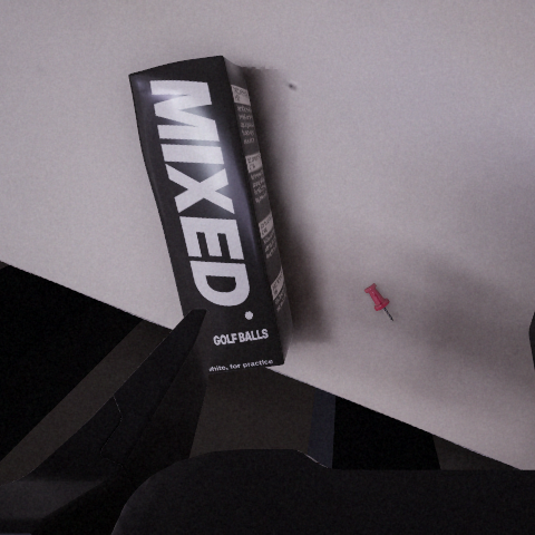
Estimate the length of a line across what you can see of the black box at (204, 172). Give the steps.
Real size ≈ 13.4 cm
Opposite edges: (182, 60), (244, 369)
Size in pixels = √((244 − 182)² + (369 − 60)²) = 315 px
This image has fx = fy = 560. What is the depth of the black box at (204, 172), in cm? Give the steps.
Distance from the camera = focal length × real size ÷ size in pixels = 560 × 13.4 ÷ 315 = 23.8 cm
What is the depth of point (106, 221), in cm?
27.9
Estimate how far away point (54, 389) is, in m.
0.739
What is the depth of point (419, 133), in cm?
26.5
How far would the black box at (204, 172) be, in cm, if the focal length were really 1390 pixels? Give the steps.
Distance from the camera = focal length × real size ÷ size in pixels = 1390 × 13.4 ÷ 315 = 59.1 cm
